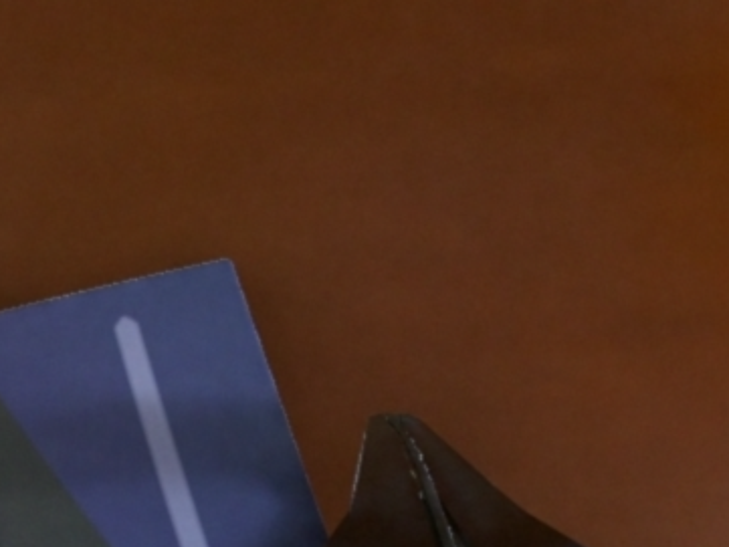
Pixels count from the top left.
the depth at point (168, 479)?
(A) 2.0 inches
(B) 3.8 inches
(B) 3.8 inches

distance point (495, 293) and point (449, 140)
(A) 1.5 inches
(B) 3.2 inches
(A) 1.5 inches

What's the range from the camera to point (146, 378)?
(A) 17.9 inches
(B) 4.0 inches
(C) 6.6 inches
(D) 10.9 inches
(B) 4.0 inches

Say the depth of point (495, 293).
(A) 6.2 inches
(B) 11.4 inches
(A) 6.2 inches

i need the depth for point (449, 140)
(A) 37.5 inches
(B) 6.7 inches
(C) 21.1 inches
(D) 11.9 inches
(B) 6.7 inches

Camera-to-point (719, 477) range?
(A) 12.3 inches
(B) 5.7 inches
(B) 5.7 inches

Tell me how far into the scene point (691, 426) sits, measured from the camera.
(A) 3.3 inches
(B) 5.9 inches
(B) 5.9 inches

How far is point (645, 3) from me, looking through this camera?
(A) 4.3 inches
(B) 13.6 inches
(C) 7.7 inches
(C) 7.7 inches

